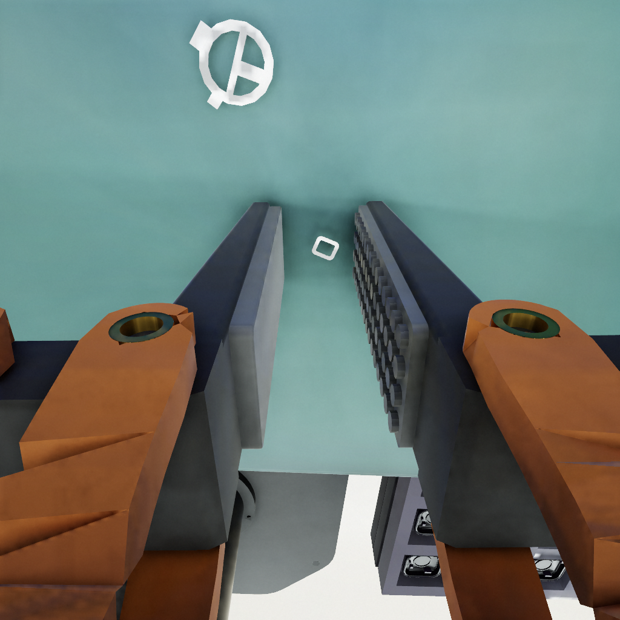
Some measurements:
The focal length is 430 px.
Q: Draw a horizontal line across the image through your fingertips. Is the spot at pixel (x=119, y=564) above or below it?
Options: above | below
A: below
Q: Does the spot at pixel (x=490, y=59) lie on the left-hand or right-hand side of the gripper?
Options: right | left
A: right
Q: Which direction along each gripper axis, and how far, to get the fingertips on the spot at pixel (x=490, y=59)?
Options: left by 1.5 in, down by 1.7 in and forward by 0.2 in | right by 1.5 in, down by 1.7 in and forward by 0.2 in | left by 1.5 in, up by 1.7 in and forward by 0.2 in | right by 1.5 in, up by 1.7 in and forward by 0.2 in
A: right by 1.5 in, up by 1.7 in and forward by 0.2 in
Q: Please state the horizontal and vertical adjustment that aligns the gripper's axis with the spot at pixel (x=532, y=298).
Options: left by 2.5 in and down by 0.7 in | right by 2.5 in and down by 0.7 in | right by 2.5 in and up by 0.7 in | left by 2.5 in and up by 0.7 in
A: right by 2.5 in and down by 0.7 in
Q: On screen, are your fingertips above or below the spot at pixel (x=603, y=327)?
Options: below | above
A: above
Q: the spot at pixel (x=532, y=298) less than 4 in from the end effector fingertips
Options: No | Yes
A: Yes
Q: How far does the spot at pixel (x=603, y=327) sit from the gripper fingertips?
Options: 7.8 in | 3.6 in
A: 3.6 in
